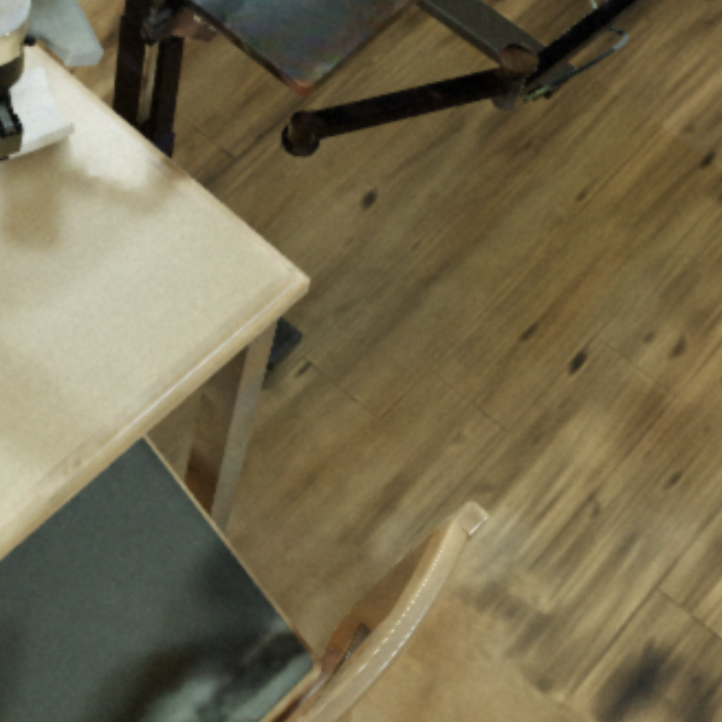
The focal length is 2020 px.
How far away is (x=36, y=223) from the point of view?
7.051 ft

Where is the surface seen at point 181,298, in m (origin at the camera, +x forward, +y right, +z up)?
(2.132, -0.190, 0.066)

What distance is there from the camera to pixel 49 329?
2089 mm

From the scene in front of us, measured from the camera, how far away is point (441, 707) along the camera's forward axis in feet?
9.160

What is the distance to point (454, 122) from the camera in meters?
3.283

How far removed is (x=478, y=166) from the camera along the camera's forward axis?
10.652ft

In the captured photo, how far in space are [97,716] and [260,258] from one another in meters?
0.532

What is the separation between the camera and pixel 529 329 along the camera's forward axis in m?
3.111

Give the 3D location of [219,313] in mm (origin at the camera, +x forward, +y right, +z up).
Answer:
(2129, -150, 50)

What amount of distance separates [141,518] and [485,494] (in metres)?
0.749

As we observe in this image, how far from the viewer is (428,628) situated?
284.5cm

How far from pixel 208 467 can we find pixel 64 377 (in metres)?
0.472

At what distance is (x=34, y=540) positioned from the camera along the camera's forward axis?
2314mm

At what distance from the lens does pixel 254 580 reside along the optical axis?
234.9 cm

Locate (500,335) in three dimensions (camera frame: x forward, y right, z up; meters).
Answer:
(3.097, 0.213, 0.039)

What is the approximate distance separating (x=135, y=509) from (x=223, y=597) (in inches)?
5.76
